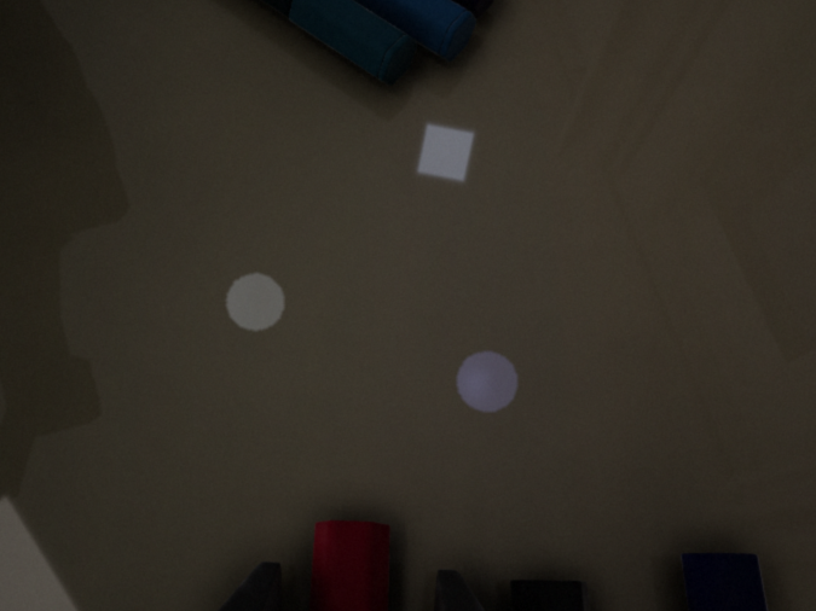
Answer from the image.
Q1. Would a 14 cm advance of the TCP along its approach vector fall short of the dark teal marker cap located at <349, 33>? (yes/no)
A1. No

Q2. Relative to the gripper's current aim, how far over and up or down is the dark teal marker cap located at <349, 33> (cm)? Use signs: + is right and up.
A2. (-0.4, 7.8)

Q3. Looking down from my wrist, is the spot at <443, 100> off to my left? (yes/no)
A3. No

